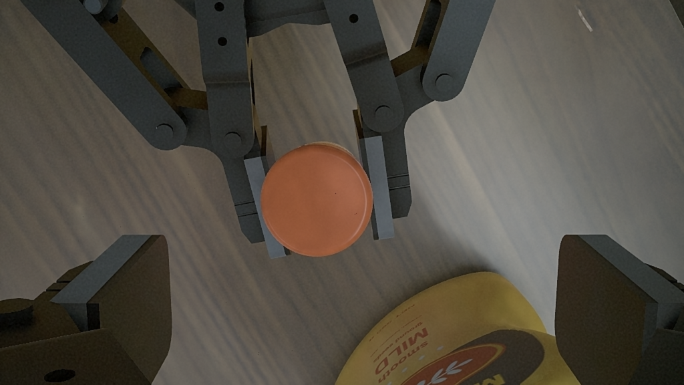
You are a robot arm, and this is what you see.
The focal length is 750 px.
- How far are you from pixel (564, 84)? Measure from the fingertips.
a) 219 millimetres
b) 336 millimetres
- a
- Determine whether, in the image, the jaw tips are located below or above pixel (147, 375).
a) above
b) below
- a
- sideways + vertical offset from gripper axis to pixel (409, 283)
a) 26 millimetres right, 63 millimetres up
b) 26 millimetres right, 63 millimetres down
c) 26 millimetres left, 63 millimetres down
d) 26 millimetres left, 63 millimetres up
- b
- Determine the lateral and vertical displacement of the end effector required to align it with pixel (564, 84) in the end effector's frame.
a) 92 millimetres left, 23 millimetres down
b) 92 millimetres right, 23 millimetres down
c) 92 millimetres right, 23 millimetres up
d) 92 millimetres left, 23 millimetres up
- c
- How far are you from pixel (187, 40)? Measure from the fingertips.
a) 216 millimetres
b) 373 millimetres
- a
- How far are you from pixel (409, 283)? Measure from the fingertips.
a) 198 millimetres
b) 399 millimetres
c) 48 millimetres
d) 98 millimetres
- a
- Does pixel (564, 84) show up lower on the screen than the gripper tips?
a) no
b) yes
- a
